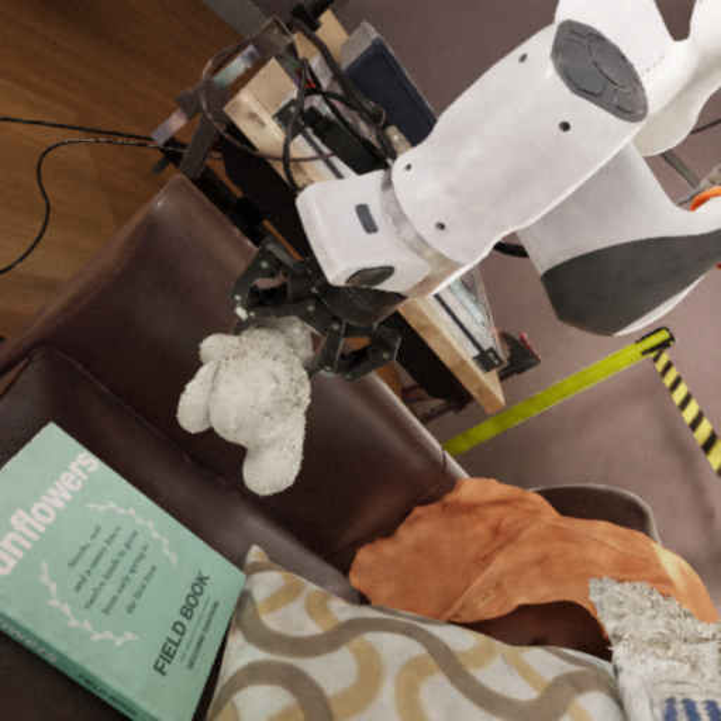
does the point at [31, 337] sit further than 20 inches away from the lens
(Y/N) Y
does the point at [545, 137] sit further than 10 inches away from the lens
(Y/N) Y
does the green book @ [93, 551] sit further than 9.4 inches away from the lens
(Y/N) Y
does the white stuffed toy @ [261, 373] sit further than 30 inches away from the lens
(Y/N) N
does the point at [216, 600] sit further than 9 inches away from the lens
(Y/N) Y
